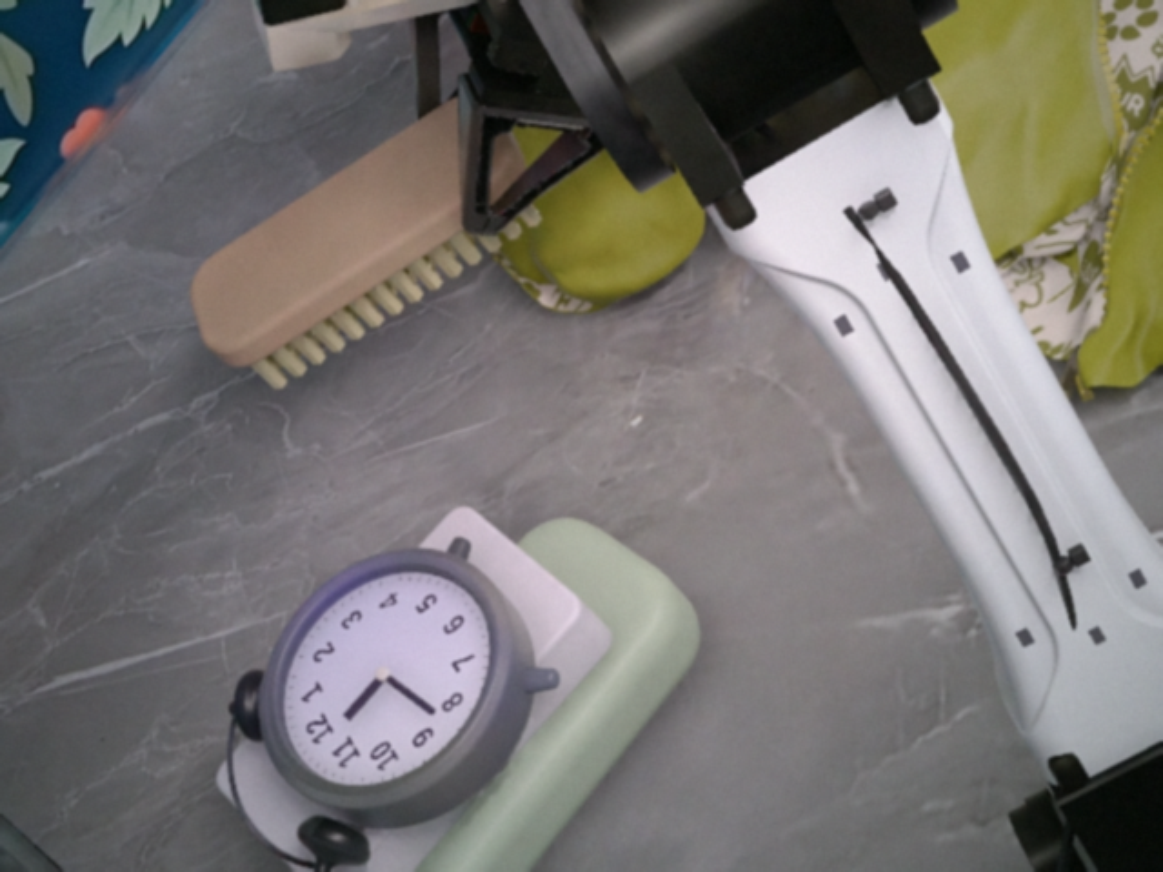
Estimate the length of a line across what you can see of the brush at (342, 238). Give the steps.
Physical size ≈ 6.0 cm
Edges: (311, 191), (392, 314)
Apparent size = √((392 − 311)² + (314 − 191)²) = 147 px
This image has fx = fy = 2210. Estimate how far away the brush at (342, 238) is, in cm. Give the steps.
Depth = focal length × physical size ÷ apparent size = 2210 × 6.0 ÷ 147 = 90.2 cm
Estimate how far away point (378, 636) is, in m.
0.818
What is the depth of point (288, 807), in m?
0.829
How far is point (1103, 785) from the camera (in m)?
0.596
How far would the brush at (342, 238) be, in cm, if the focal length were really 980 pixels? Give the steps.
Depth = focal length × physical size ÷ apparent size = 980 × 6.0 ÷ 147 = 40.0 cm
